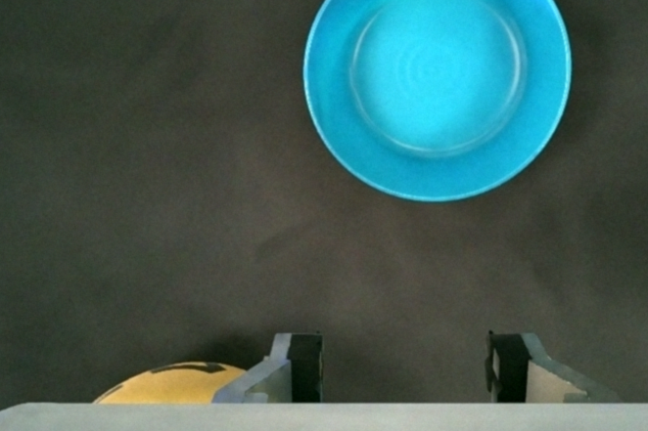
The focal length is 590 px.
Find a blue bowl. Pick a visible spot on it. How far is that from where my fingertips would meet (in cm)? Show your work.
Where the fingertips would meet: pixel (404, 353), depth ≈ 18.5 cm
Blue bowl: pixel (428, 105), depth ≈ 31.0 cm
Ahead = object depth − fingertip depth = 31.0 − 18.5 = 12.5 cm
Right of the fingertips ≈ 2.2 cm
Down from the fingertips ≈ -8.9 cm
Straight-line distance = √(ahead² + right² + down²) = √(12.5² + 2.2² + (-8.9)²) = 15.5 cm
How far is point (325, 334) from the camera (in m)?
0.346
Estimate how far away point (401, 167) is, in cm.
29.7
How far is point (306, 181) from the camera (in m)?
0.332
